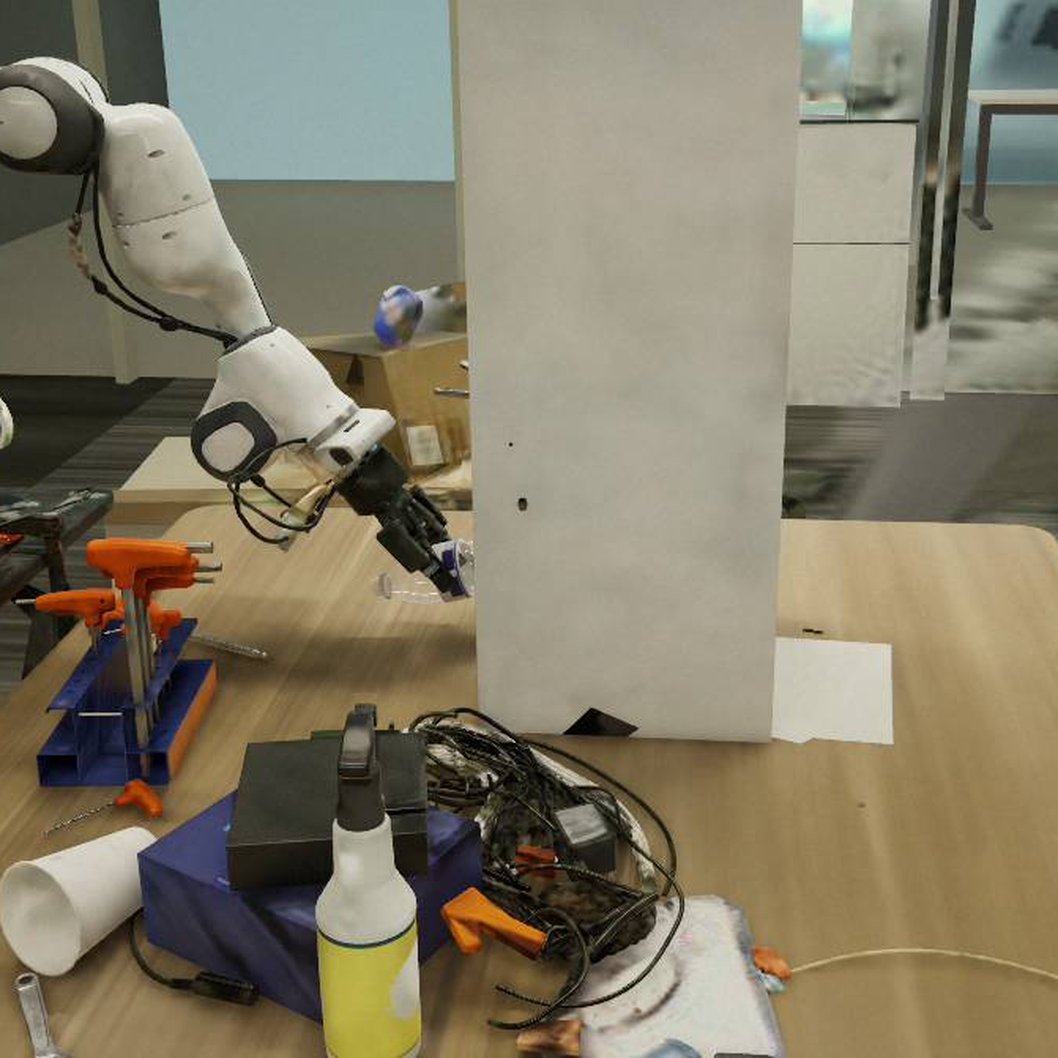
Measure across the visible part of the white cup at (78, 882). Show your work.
Physical size: about 7.6 cm
Edges: (68, 848), (97, 942)
Size in the image = sqrt((97 - 68)^2 + (942 - 848)^2) = 98 px
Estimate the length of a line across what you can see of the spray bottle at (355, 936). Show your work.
Physical size: about 6.7 cm
Edges: (317, 938), (416, 934)
Size in the image = sqrt((416 - 317)^2 + (938 - 934)^2) = 99 px
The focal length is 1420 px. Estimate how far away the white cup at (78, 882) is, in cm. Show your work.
Depth = focal length * physical size / size in the image = 1420 * 7.6 / 98 = 110.1 cm
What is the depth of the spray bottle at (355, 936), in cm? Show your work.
Depth = focal length * physical size / size in the image = 1420 * 6.7 / 99 = 96.1 cm
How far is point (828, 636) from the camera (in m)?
1.63
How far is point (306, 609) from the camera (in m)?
1.71
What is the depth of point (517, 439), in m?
1.33
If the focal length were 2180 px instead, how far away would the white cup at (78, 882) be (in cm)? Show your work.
Depth = focal length * physical size / size in the image = 2180 * 7.6 / 98 = 169.1 cm
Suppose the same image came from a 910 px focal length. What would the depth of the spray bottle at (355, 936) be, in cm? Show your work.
Depth = focal length * physical size / size in the image = 910 * 6.7 / 99 = 61.6 cm
